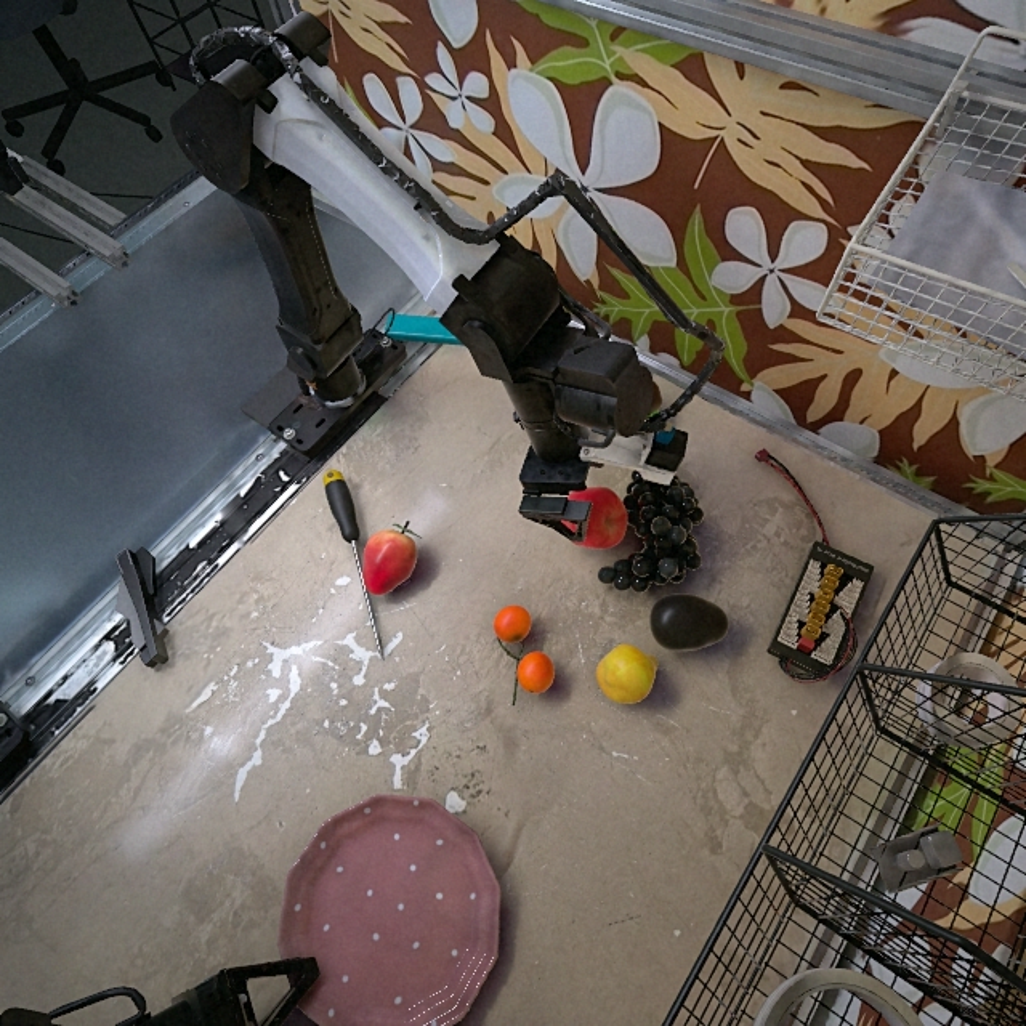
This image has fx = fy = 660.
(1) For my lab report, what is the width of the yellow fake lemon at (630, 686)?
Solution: approximately 5.4cm
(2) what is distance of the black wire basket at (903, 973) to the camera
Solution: approximately 33.7cm
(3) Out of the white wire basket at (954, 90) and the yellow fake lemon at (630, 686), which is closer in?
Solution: the white wire basket
